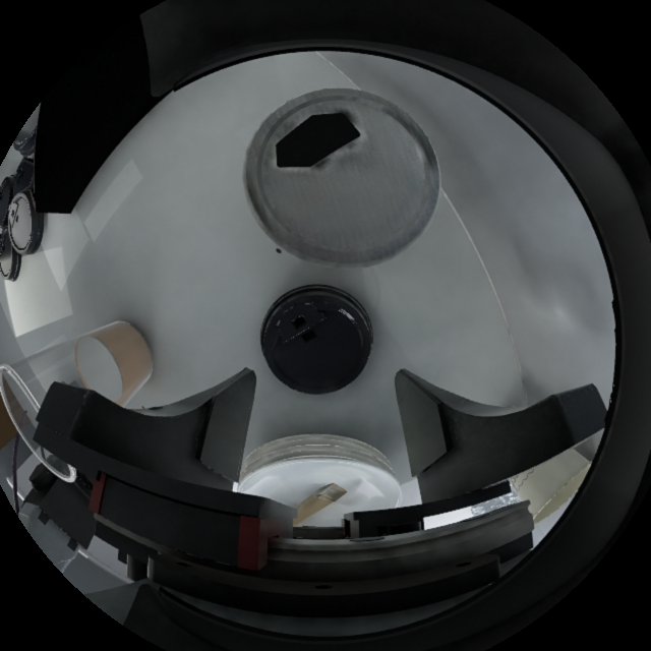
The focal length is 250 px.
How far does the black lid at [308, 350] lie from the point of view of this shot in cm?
Maybe 18.6 cm.
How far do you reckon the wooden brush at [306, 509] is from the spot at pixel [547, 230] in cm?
About 29.8 cm.
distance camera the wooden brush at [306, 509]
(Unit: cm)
The camera is 20.3 cm from the wooden brush at [306, 509].
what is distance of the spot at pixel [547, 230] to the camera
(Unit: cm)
That's 9.2 cm.
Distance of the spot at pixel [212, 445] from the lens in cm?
The camera is 8.4 cm from the spot at pixel [212, 445].
